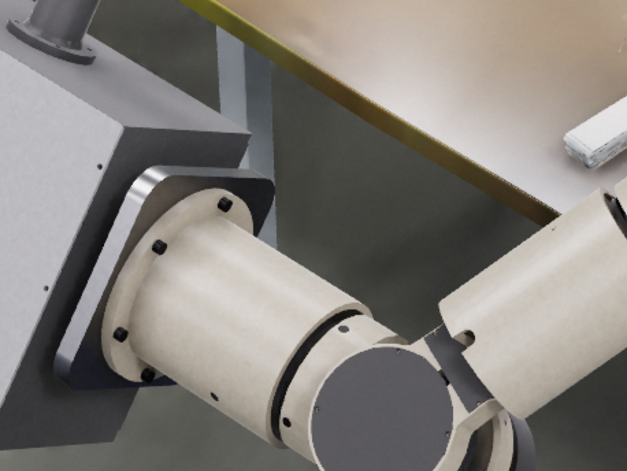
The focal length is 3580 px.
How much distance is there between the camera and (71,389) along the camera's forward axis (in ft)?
8.682

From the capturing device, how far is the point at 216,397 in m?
2.538

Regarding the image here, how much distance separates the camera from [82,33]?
8.706 ft

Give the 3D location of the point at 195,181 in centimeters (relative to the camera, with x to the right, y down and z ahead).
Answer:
(-8.5, -3.9, 256.0)

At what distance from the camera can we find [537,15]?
3334 millimetres

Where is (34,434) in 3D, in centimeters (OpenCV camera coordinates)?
(-20.5, 14.7, 263.6)

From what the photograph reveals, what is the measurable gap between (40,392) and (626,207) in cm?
49.5

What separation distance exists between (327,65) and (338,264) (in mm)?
868

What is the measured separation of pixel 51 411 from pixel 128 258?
0.164 m

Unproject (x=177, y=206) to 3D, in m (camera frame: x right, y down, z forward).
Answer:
(-0.097, -0.021, 2.553)

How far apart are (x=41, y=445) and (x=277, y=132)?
1.669 meters

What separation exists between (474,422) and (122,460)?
1.571 m

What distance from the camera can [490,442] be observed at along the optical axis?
2.462m

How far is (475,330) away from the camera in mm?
2375

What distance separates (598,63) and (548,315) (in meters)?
0.957

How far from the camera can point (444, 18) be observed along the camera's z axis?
10.938ft

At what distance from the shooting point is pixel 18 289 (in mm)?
2568

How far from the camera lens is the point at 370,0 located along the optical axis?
3.352 meters
